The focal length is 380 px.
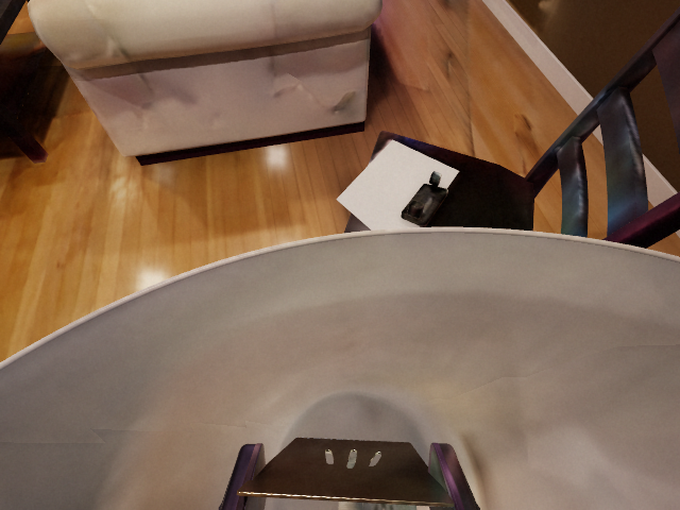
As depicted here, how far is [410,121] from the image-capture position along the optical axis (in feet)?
5.842

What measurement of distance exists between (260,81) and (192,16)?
309mm

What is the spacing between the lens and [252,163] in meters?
1.655

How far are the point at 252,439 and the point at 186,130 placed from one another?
152.1 centimetres

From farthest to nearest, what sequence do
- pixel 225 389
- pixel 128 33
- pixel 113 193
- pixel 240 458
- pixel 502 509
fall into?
pixel 113 193 > pixel 128 33 > pixel 502 509 > pixel 225 389 > pixel 240 458

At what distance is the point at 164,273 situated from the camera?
1.367m

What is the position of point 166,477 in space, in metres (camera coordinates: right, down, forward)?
(-0.084, 0.107, 0.183)

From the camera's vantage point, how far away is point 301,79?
1455 millimetres

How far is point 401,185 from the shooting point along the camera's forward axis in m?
0.970

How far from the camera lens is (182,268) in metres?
1.378

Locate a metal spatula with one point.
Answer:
(303, 479)

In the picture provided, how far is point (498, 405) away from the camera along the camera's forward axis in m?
0.223

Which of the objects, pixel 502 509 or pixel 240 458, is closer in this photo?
pixel 240 458

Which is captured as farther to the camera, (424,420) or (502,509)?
(424,420)

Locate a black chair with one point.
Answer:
(483, 181)

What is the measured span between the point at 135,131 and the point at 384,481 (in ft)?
5.584

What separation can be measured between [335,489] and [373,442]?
0.088 meters

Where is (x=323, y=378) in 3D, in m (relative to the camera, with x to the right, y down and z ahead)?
(-0.013, 0.094, 0.289)

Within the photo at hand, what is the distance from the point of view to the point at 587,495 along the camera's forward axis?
0.180 metres
